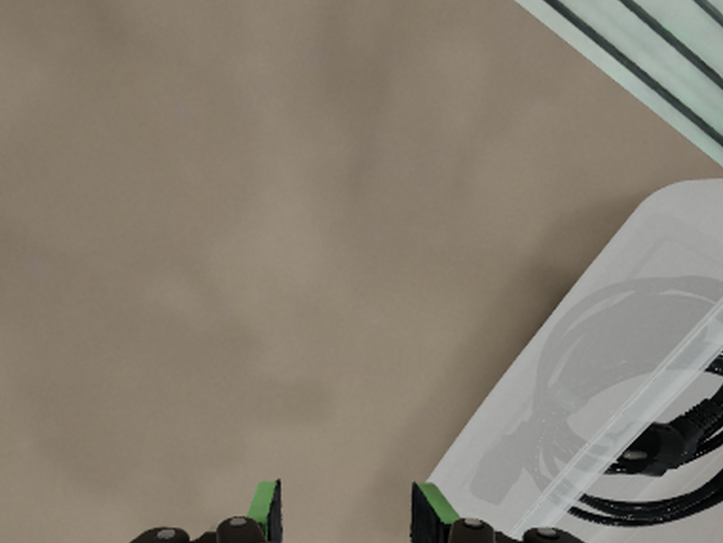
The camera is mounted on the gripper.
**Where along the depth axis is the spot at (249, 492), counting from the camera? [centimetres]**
31.8

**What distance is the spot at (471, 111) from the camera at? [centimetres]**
26.3

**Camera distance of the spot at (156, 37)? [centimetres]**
23.7

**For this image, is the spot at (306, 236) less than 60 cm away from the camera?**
yes

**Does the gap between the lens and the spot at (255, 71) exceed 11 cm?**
yes

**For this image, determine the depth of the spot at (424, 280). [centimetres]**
28.6

